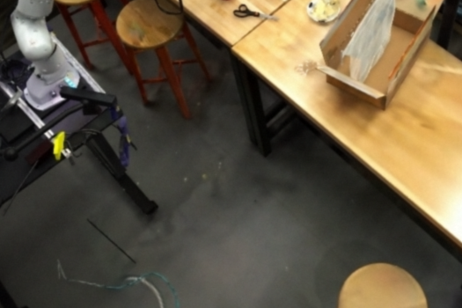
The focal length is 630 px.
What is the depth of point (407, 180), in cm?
224.9
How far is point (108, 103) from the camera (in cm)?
193.9
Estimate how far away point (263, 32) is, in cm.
262.7
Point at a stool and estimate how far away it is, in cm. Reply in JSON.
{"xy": [373, 293], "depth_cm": 234.2}
